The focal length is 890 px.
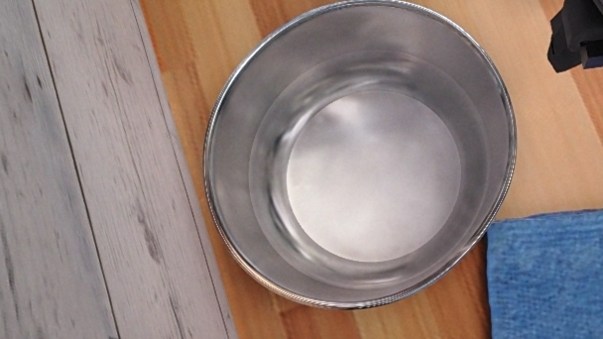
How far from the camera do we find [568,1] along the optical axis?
220mm

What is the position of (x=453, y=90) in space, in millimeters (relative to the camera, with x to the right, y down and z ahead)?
(62, -32, 361)

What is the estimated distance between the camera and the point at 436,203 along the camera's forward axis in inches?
14.18

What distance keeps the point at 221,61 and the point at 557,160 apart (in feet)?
0.500

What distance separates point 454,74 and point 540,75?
4.0cm

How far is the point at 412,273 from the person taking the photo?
0.350m

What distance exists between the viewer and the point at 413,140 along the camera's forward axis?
36.9 centimetres

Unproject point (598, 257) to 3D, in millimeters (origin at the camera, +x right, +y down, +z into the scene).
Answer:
(114, 34, 334)

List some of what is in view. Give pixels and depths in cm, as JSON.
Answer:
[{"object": "silver metal bowl", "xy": [397, 184], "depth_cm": 36.6}]

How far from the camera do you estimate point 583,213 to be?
0.341 metres

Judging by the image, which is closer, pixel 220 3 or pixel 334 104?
pixel 334 104

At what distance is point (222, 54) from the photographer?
0.399 m

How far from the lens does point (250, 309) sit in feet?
1.210

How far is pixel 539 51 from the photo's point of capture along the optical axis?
14.46 inches

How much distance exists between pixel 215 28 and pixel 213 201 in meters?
0.101

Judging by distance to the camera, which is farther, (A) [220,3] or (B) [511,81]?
(A) [220,3]

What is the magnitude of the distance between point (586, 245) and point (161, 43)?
20.6 cm
